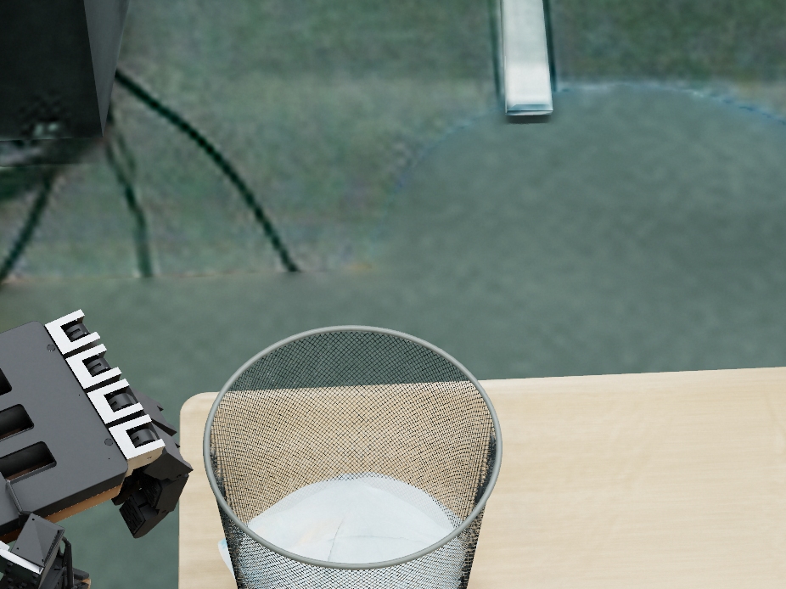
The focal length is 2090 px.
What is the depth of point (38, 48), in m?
2.800
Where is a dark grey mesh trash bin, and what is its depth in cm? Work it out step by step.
Pixel: (216, 488)
Edges: (204, 464), (500, 464)
Size in pixels = 500 - 204 = 296 px
Physical size ~ 23.4 cm
Depth = focal length * physical size / size in pixels = 2090 * 23.4 / 296 = 165.2 cm
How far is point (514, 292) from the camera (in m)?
2.855
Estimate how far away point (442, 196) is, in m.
2.964
